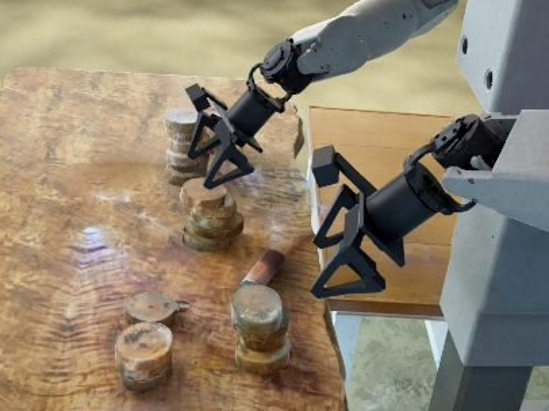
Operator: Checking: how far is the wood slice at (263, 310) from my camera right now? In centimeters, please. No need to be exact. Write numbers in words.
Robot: One hundred seventeen centimetres.
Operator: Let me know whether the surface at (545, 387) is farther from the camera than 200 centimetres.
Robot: Yes.
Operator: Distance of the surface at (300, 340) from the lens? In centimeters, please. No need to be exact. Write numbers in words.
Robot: One hundred twenty-five centimetres.
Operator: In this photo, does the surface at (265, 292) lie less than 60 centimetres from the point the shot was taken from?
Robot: No.
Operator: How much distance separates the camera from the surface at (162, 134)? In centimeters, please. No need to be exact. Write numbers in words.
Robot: One hundred seventy-four centimetres.
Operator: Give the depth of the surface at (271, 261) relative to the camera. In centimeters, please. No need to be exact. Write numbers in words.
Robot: One hundred thirty-six centimetres.
